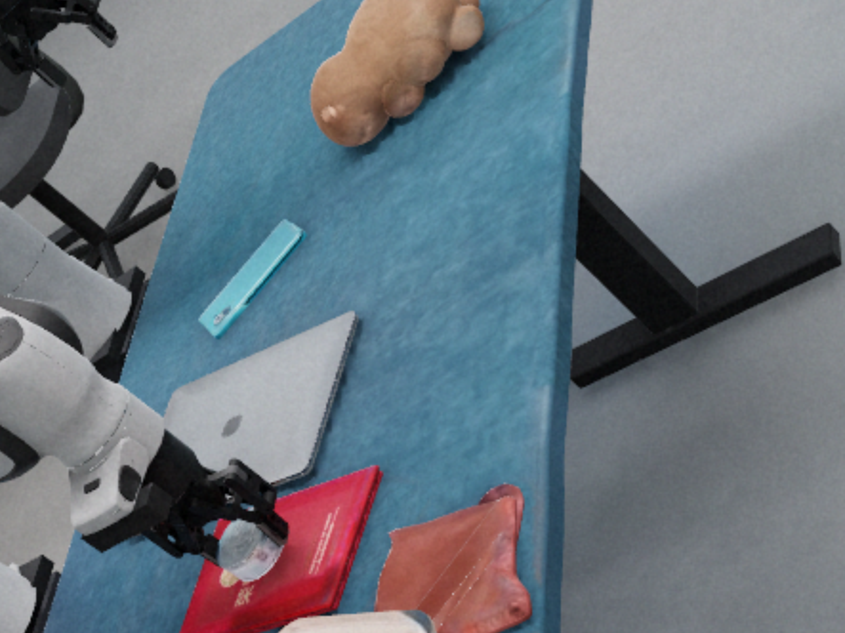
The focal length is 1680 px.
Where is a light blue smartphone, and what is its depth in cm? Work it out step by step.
Position in the image: (269, 256)
Edges: (207, 330), (295, 227)
Size in the image = sqrt((295 - 207)^2 + (330 - 227)^2) = 135 px
True size: about 16.3 cm
Distance from the camera = focal length * true size / size in the image = 1680 * 16.3 / 135 = 202.8 cm
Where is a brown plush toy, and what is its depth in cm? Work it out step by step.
Position in the image: (412, 54)
Edges: (352, 20), (424, 85)
Size in the image = sqrt((424 - 352)^2 + (85 - 20)^2) = 97 px
True size: about 11.5 cm
Distance from the camera = focal length * true size / size in the image = 1680 * 11.5 / 97 = 199.2 cm
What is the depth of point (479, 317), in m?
1.615
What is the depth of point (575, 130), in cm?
171.8
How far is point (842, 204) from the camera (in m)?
2.480
